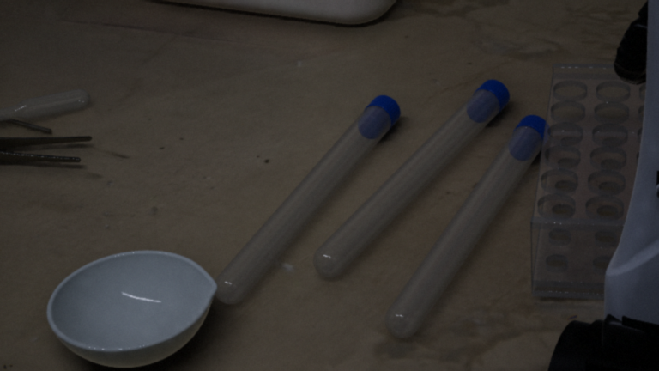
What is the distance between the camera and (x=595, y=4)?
32.78 inches

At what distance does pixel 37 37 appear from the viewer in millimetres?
857

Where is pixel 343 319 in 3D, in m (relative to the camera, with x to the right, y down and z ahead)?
(0.006, 0.054, 0.613)

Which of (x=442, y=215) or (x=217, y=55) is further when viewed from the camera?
(x=217, y=55)

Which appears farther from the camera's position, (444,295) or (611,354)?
(444,295)

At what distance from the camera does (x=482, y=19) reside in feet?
2.721

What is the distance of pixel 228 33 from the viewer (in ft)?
2.761

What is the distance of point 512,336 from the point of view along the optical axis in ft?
1.953

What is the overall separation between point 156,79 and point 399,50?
0.425 feet

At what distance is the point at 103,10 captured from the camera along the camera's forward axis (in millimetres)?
880

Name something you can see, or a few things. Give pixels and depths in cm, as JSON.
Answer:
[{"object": "plastic dropper", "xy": [82, 99], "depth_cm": 77.6}, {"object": "test tube", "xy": [416, 290], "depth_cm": 60.2}, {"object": "small white bowl", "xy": [154, 295], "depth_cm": 62.5}, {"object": "metal tweezers", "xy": [4, 142], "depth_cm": 74.7}]

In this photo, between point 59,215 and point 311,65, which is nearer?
point 59,215

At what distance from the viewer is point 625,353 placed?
33.9cm

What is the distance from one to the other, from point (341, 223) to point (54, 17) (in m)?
0.286

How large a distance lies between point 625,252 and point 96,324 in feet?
1.076

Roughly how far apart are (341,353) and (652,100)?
30.4 centimetres

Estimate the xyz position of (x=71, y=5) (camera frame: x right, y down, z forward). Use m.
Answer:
(-0.151, -0.105, 0.889)

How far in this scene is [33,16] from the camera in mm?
881
